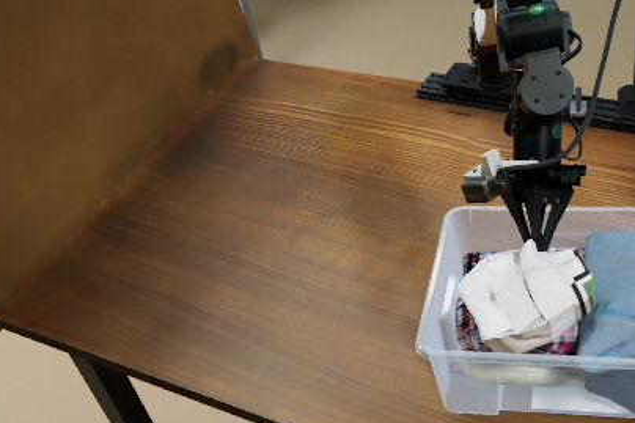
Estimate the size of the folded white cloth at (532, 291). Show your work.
Physical size: about 14.7 cm
Endpoints: (476, 322), (585, 264)
Size in pixels = sqrt((585 - 476)^2 + (322 - 264)^2) = 123 px
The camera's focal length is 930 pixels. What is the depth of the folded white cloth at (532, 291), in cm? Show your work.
Distance = focal length * physical size / size in pixels = 930 * 14.7 / 123 = 111.1 cm
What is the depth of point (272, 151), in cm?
168.9
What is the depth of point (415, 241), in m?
1.452
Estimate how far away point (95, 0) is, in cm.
157.5
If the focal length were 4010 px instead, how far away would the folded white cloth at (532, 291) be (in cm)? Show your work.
Distance = focal length * physical size / size in pixels = 4010 * 14.7 / 123 = 479.2 cm
